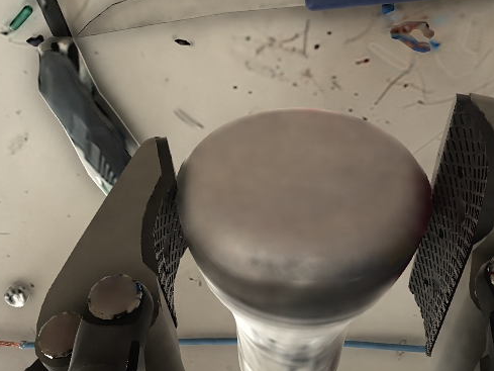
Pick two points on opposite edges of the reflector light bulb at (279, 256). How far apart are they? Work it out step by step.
True size: about 4.5 cm
Endpoints: (175, 198), (371, 307)
Apparent size = sqrt((371 - 175)^2 + (307 - 198)^2) = 224 px
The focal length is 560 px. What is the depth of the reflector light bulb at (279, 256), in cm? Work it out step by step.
Distance = focal length * true size / apparent size = 560 * 4.5 / 224 = 11.2 cm
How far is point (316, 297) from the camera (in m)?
0.103
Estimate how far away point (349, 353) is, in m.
0.321
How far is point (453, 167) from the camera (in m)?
0.103
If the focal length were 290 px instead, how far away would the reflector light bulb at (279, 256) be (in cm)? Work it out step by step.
Distance = focal length * true size / apparent size = 290 * 4.5 / 224 = 5.8 cm
